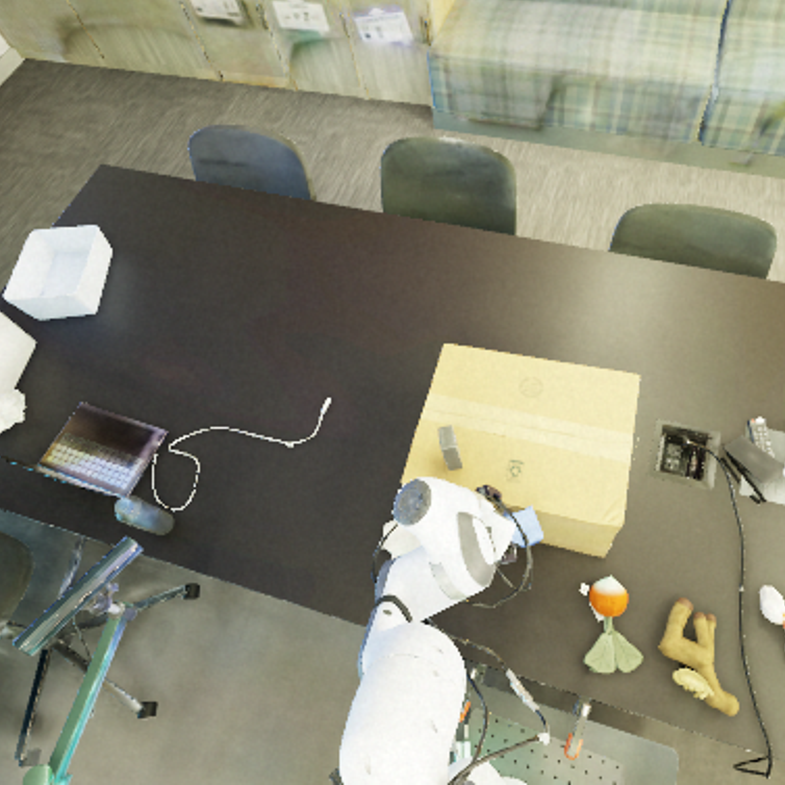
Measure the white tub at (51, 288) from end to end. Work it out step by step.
Physical size ≈ 31.1 cm
Edges: (46, 318), (70, 227)
Size in the image = sqrt((70 - 46)^2 + (318 - 227)^2) = 94 px
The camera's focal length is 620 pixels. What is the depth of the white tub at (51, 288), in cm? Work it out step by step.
Depth = focal length * physical size / size in the image = 620 * 31.1 / 94 = 205.1 cm
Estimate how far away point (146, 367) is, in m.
1.826
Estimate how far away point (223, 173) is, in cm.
238.1
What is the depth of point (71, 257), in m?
2.047
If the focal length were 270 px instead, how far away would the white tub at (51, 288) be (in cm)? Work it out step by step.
Depth = focal length * physical size / size in the image = 270 * 31.1 / 94 = 89.3 cm
